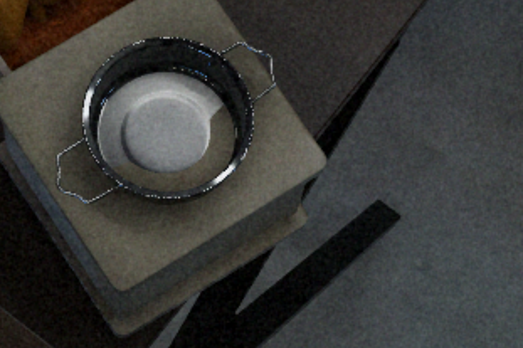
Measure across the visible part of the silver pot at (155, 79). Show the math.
Physical size ≈ 9.8 cm
Opposite edges: (165, 37), (165, 205)
Size in pixels = 205 − 37 = 168 px
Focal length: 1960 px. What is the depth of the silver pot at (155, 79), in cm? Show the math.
Distance from the camera = focal length × physical size / size in pixels = 1960 × 9.8 / 168 = 114.3 cm
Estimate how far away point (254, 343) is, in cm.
150.7
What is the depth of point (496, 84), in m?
2.063
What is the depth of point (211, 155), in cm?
114.9
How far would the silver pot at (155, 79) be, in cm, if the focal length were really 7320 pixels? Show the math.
Distance from the camera = focal length × physical size / size in pixels = 7320 × 9.8 / 168 = 427.0 cm
